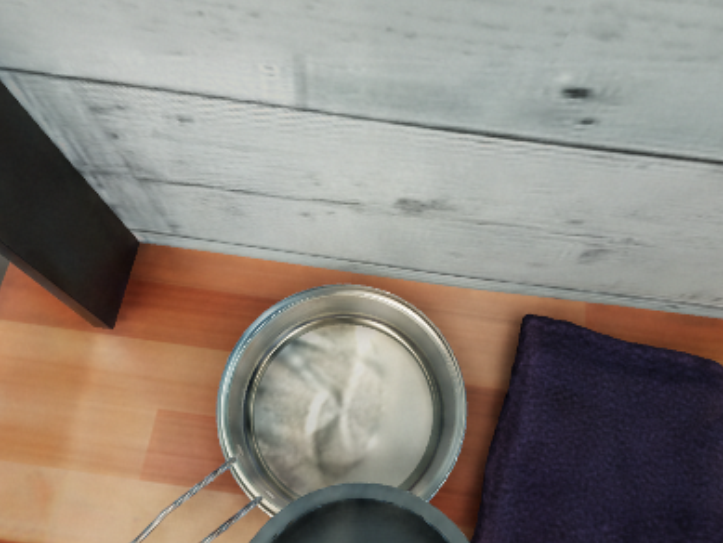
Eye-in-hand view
The camera depth at the silver metal pot located at (368, 398) is 9.6 inches.
In this image, the depth of the purple cloth located at (606, 519) is roughly 8.6 inches.
In this image, the depth of the spot at pixel (8, 177) is roughly 6.9 inches.
Relative to the camera, the spot at pixel (166, 251) sits at a depth of 10.6 inches.
